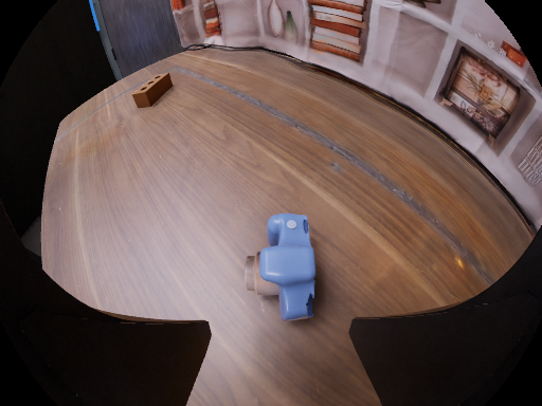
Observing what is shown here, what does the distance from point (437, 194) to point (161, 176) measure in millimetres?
389

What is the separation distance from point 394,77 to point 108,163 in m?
0.56

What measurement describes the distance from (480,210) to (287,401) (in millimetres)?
378

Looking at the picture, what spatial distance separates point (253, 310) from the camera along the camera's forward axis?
0.519ft

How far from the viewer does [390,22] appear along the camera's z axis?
216 millimetres

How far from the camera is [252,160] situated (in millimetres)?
253

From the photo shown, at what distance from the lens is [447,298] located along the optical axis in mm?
148

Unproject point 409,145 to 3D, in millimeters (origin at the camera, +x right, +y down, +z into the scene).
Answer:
(235, -98, 280)

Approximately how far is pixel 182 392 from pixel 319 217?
0.19 metres

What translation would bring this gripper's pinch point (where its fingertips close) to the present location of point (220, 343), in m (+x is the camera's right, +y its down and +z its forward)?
(-0.048, 0.055, 0.052)

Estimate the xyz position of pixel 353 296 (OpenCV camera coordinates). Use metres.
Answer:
(0.075, 0.086, 0.162)

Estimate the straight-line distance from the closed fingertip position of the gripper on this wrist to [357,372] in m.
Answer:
0.11

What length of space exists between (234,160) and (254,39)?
0.55 m

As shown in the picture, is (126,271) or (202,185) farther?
(202,185)

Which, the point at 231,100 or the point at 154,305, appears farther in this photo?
the point at 231,100

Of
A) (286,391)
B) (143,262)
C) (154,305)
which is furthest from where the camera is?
(143,262)

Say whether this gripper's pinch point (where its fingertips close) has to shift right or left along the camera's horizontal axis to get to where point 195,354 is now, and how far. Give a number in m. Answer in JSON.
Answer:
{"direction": "left", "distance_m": 0.038}

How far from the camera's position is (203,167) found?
24.8 centimetres

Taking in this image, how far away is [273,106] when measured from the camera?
32.7 centimetres

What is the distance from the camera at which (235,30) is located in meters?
0.51

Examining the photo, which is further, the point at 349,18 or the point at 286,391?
the point at 349,18

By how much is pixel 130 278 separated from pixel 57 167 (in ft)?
1.28

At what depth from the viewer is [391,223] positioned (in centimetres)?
20.2

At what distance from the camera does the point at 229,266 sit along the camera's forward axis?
18.0cm

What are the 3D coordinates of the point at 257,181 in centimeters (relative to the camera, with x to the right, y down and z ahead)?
(-1.5, -2.5, 23.4)

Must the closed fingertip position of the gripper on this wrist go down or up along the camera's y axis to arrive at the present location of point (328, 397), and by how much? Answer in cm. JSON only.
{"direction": "down", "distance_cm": 10.0}

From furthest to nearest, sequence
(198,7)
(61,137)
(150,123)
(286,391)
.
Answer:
(198,7) > (61,137) > (150,123) > (286,391)
